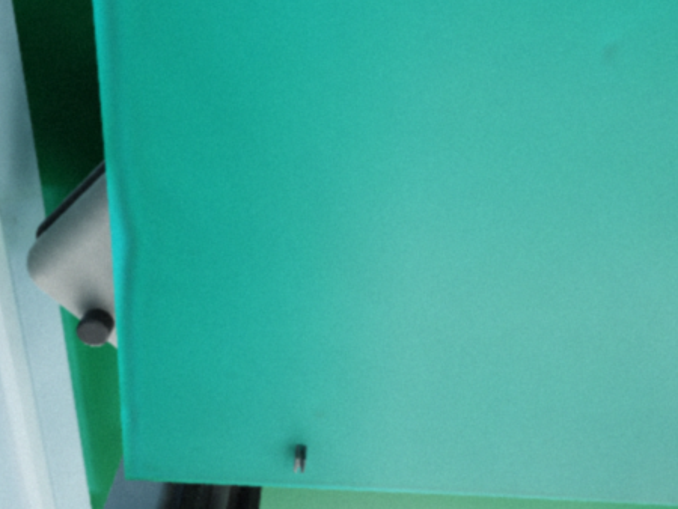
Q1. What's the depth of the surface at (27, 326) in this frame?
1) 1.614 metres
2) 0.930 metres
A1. 2) 0.930 metres

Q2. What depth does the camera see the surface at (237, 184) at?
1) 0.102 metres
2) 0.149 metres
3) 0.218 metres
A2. 2) 0.149 metres

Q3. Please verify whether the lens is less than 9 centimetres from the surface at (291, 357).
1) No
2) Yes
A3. 1) No

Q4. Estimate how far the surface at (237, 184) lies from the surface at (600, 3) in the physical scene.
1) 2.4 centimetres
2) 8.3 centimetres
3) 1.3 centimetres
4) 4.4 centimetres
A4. 2) 8.3 centimetres

